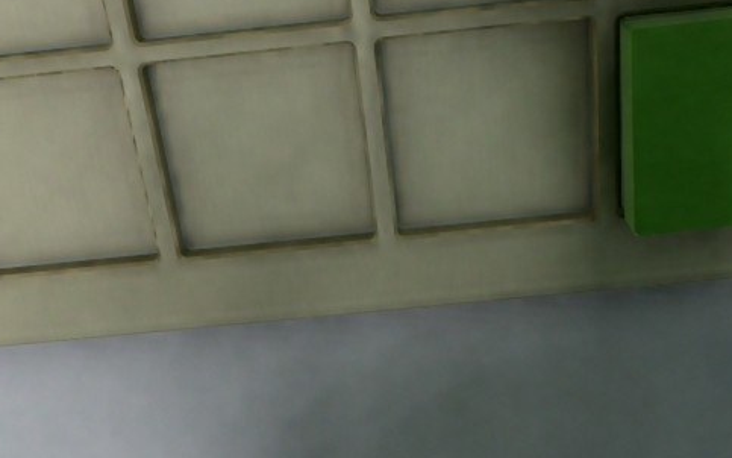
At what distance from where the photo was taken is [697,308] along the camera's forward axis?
0.124 m

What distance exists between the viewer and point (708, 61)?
0.312 feet

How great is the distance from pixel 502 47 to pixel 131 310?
0.198ft

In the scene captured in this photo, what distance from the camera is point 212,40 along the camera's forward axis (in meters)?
0.105

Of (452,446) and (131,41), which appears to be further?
(452,446)

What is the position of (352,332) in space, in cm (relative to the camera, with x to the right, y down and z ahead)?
(-0.2, 1.5, 12.8)

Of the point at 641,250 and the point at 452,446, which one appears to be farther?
the point at 452,446

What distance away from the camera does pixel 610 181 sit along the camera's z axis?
0.110 m

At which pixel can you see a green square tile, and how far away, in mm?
(726, 99), 97 mm

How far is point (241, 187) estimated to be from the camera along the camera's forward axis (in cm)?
11.5

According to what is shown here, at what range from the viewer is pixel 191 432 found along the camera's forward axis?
0.445 feet

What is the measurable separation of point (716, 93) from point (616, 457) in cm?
6.3

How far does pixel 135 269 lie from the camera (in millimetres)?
117

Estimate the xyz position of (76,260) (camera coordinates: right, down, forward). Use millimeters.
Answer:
(-39, 4, 120)

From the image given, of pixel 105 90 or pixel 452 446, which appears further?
pixel 452 446

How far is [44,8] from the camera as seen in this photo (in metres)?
0.107

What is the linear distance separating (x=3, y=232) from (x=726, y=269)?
0.096 metres

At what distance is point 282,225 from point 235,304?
12mm
